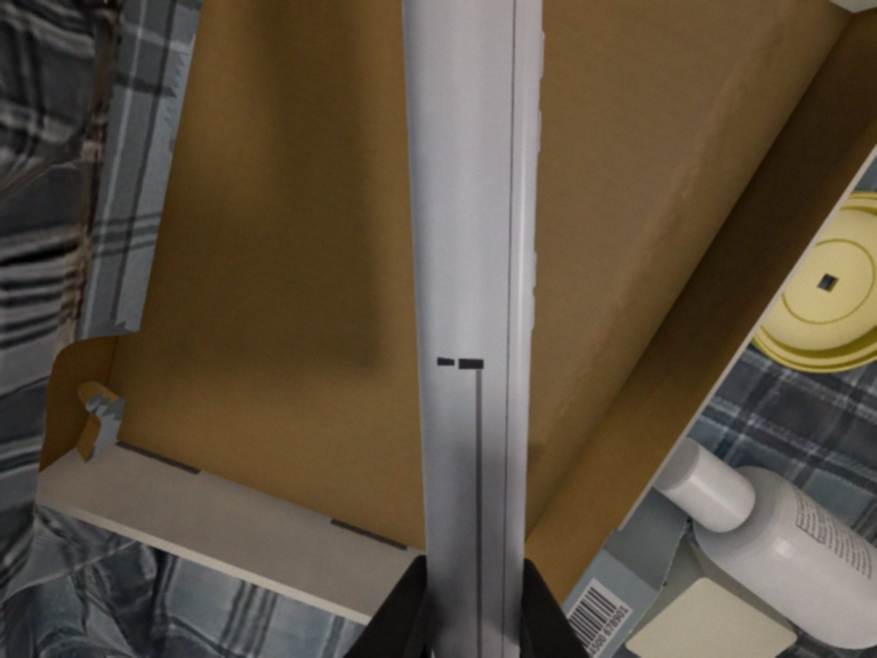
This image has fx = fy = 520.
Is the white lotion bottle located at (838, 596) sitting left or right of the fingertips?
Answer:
right
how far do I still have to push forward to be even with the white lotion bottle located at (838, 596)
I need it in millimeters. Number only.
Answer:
59
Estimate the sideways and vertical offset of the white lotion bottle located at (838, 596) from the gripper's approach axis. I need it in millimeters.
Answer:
119 right, then 58 down
